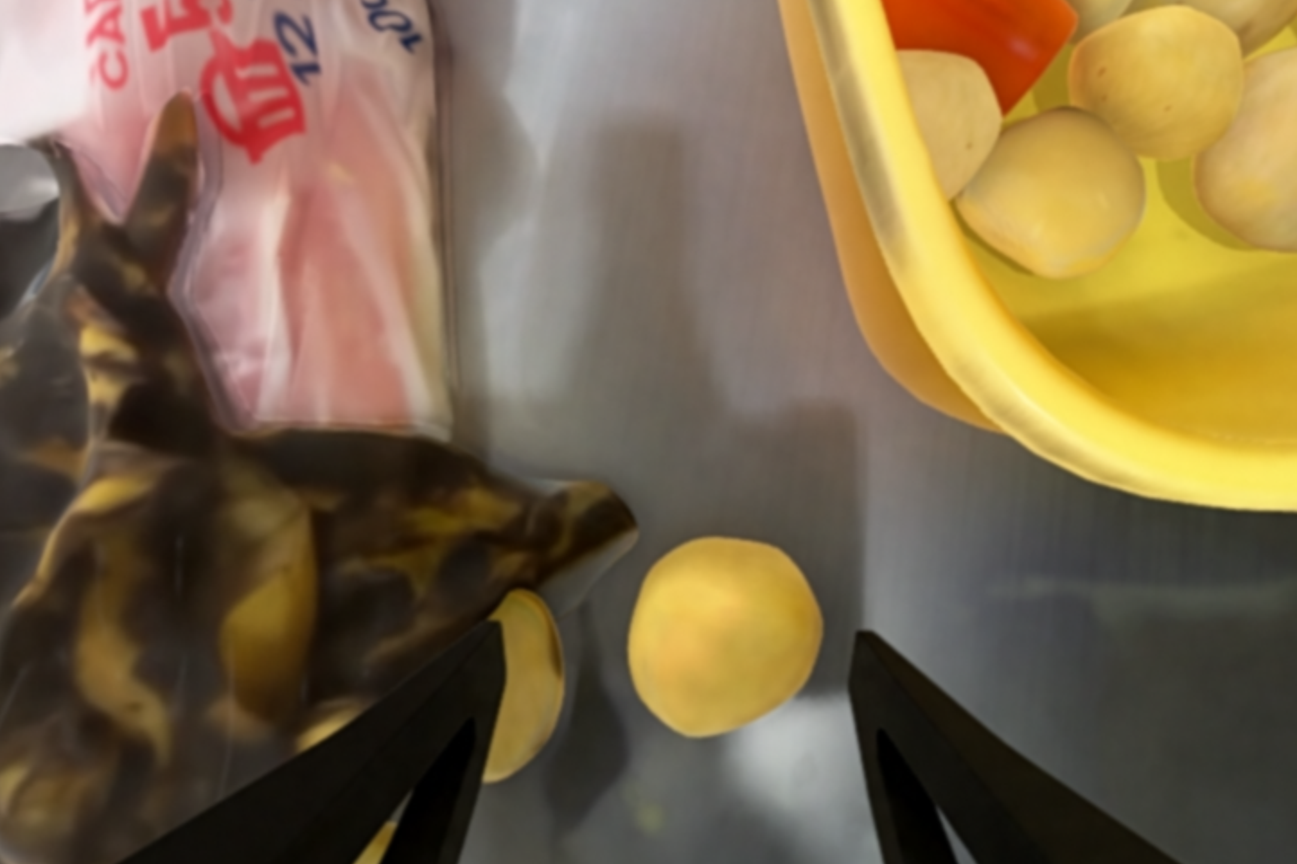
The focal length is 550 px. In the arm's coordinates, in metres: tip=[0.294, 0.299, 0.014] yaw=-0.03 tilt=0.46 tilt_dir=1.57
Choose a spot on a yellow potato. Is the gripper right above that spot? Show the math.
Yellow potato: pixel (730, 606)
Spot straight below the gripper: (680, 619)
Offset right in the image ≈ 0.011 m
Offset up in the image ≈ 0.003 m
Image right, in the arm's axes = (cos(yaw), sin(yaw)) = (cos(-0.03), sin(-0.03)) = (1.000, -0.030)
Image up, in the arm's axes = (-sin(yaw), cos(yaw)) = (0.030, 1.000)
Move = offset right × image right + offset up × image up = 0.011 × (1.000, -0.030) + 0.003 × (0.030, 1.000) = (0.011, 0.003) m
Goal = tip + move = (0.294, 0.299) + (0.011, 0.003) = (0.305, 0.302) m
Distance to move = √(0.011² + 0.003²) = 0.011 m
Lined up (within 0.02 m)? 0.011 < 0.02, so yes
